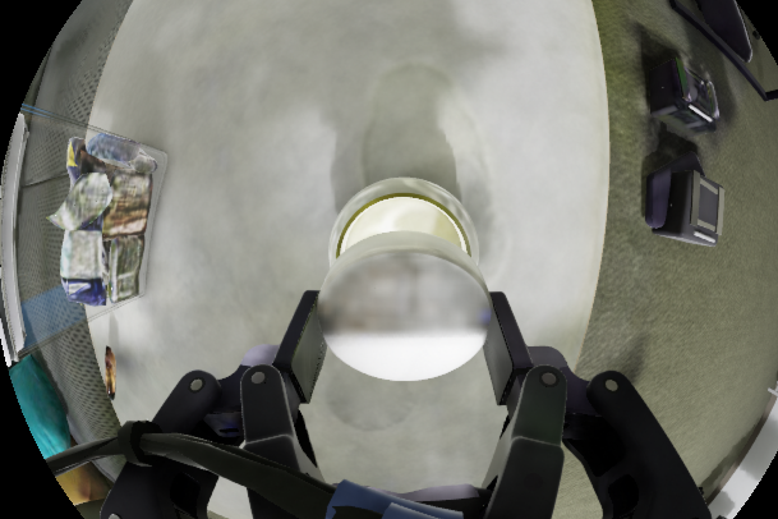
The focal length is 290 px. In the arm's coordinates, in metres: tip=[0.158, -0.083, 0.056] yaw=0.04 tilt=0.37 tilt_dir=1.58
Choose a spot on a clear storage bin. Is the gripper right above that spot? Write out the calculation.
Clear storage bin: pixel (107, 220)
Spot straight below the gripper: (404, 288)
Gap right in the picture ≈ -0.212 m
Gap up in the picture ≈ 0.044 m
Picture right, in the arm's axes = (cos(yaw), sin(yaw)) = (cos(0.04), sin(0.04)) = (0.999, 0.040)
Picture up, in the arm's axes = (-sin(yaw), cos(yaw)) = (-0.040, 0.999)
Move = gap right × picture right + gap up × picture up = -0.212 × (0.999, 0.040) + 0.044 × (-0.040, 0.999) = (-0.214, 0.035) m
New position = tip + move = (0.158, -0.083) + (-0.214, 0.035) = (-0.056, -0.048) m
Distance to move = √((-0.214)² + 0.035²) = 0.217 m
Lined up (within 0.02 m)? 0.217 ≥ 0.02, so no
